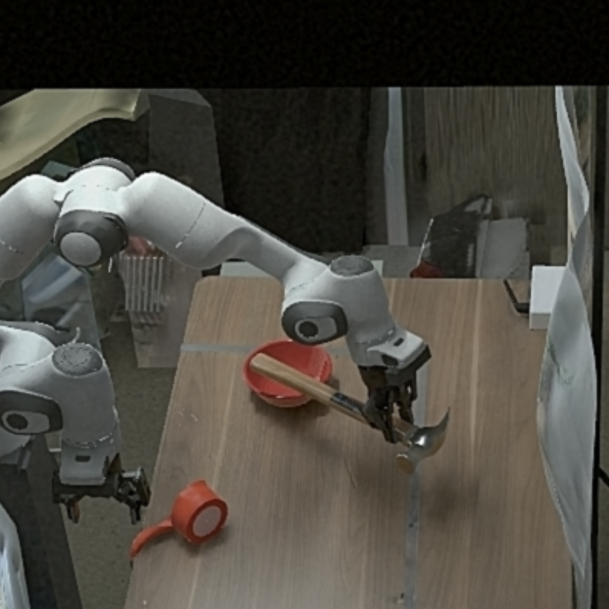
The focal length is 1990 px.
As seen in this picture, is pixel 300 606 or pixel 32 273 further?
pixel 32 273

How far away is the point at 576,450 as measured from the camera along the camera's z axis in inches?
100.41

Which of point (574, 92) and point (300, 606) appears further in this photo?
point (574, 92)

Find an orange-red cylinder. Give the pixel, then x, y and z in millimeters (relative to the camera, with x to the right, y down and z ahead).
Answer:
[196, 501], at (-183, 333, 3377)

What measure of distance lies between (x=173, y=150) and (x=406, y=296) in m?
1.17

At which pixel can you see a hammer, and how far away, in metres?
(326, 392), 3.502 metres

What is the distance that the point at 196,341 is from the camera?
3.83m

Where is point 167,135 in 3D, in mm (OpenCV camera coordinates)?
(-334, -412, 4845)

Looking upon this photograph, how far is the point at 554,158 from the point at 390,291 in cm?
141.0

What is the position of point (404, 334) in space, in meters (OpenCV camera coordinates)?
(0.166, 0.049, 3.315)

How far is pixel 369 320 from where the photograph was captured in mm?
3273

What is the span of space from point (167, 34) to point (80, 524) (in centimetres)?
312.3

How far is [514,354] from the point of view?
3.73 meters

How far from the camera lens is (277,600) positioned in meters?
3.31

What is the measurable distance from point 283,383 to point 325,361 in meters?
0.16

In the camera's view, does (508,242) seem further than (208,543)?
Yes

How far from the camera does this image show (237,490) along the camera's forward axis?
138.26 inches

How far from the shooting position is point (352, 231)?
5.33 m

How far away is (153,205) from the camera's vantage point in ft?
10.46
